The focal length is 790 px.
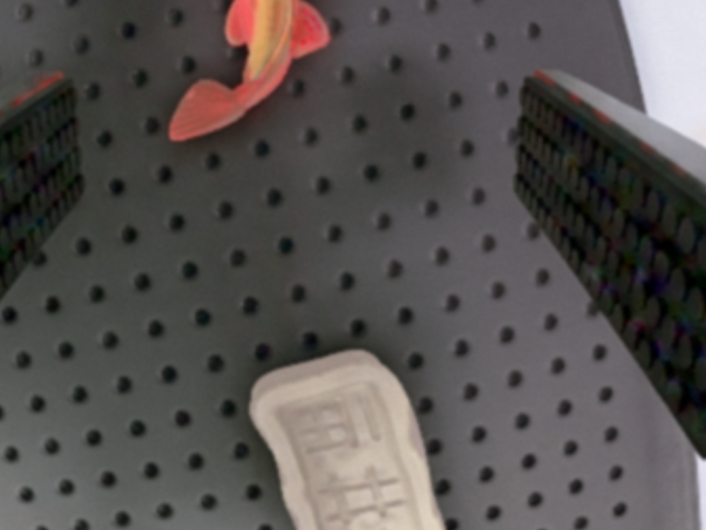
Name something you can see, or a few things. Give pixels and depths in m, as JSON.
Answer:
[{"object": "red fish figurine", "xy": [281, 34], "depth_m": 0.185}, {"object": "beige strip mould", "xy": [373, 499], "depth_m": 0.207}]

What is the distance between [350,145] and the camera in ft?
0.659

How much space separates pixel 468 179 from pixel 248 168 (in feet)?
0.189

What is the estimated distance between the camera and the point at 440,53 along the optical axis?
0.659 feet

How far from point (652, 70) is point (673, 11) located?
1.9cm

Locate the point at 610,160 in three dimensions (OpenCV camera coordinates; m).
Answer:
(0.029, -0.011, 0.084)

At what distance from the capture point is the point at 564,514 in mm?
222

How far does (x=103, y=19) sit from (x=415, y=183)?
0.092 metres

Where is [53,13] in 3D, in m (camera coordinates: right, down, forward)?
(-0.078, -0.066, 0.189)

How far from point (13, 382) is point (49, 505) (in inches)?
1.51

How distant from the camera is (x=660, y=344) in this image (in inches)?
2.91

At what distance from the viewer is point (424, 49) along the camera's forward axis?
0.652ft

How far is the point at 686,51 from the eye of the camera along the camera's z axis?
209mm

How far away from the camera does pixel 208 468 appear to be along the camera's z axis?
21.1 centimetres

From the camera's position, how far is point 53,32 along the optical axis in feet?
0.622
